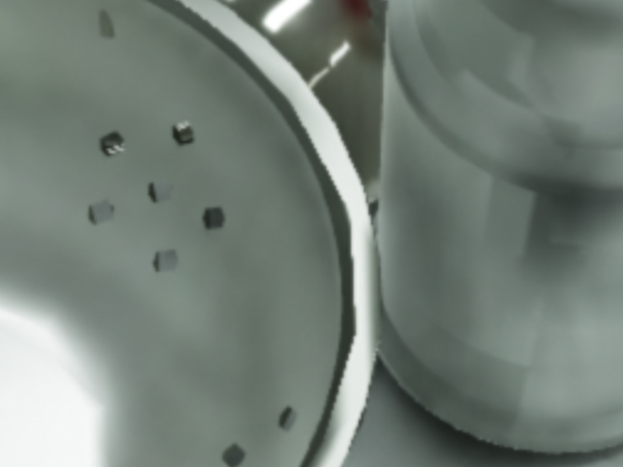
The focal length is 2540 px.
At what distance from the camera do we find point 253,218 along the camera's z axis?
271mm

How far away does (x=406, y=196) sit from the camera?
0.852 feet

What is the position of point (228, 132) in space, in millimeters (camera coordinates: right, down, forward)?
(-9, -11, 271)

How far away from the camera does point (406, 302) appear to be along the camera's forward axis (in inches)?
10.83

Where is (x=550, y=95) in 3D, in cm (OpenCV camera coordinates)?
(2.2, -1.3, 23.5)

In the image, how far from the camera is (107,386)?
27.5cm

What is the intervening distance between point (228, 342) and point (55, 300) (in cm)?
2.2

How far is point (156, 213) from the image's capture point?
0.916 ft

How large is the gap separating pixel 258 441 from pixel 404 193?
0.03 metres

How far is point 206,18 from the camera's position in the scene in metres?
0.26

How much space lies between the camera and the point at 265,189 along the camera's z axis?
0.881 ft

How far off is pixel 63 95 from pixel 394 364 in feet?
0.16

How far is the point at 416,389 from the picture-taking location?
0.924 ft

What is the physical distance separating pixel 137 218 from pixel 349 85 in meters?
0.03

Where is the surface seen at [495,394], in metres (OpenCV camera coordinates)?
(0.020, 0.017, 0.275)

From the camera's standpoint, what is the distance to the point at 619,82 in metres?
0.23
